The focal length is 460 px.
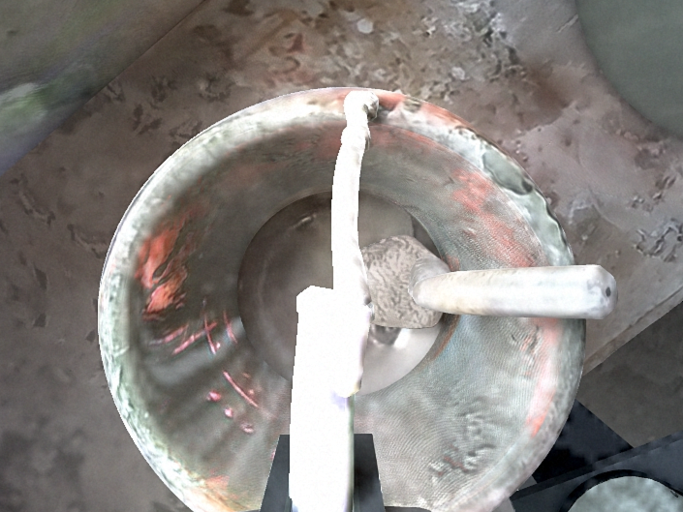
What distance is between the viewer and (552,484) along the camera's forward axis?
50.8 cm

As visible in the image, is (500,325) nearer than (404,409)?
Yes

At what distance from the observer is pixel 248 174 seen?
1.007ft

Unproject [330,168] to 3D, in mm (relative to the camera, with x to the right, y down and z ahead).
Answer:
(-8, -66, 343)

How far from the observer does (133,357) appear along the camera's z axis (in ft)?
0.937

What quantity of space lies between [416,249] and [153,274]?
0.666ft

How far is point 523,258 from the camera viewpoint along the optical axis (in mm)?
300

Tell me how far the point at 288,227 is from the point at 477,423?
227mm

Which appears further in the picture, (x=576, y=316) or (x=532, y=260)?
(x=532, y=260)

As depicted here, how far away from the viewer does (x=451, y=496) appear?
0.297m

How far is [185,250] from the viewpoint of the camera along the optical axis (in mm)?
318

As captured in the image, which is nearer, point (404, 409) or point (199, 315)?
point (199, 315)

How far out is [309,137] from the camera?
0.933 ft

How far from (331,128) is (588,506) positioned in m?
0.478

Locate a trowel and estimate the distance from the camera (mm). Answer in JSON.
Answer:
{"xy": [416, 288], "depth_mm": 335}

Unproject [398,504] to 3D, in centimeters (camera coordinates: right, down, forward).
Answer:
(3.8, 16.5, 30.6)

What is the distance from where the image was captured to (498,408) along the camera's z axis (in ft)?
1.051

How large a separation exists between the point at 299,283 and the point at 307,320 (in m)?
0.335
